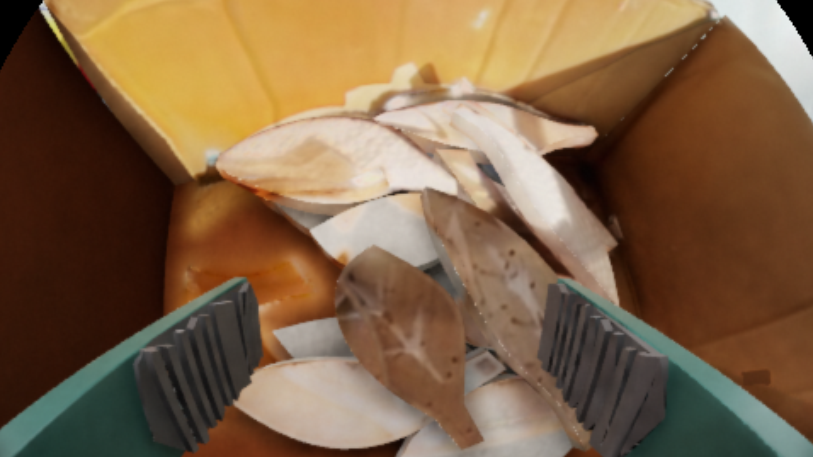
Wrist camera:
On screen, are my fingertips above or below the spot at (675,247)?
The fingertips appear below the spot at (675,247) in the 2D image.
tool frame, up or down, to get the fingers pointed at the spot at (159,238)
Go up.
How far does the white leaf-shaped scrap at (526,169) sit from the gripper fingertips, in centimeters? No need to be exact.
I'd put it at 9 centimeters.
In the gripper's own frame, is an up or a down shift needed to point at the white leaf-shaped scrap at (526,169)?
Move the gripper up.
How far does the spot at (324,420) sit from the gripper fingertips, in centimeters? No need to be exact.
I'd put it at 6 centimeters.
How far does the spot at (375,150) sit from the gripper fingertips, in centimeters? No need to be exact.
I'd put it at 8 centimeters.
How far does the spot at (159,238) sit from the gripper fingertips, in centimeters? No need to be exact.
I'd put it at 14 centimeters.
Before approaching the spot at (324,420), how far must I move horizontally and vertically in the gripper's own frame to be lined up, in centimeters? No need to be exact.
Move the gripper 3 centimeters left and 5 centimeters down.
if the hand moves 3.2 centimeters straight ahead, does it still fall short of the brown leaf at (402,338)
no
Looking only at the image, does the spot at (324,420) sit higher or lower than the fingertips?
In the image, the spot at (324,420) appears lower than the fingertips.
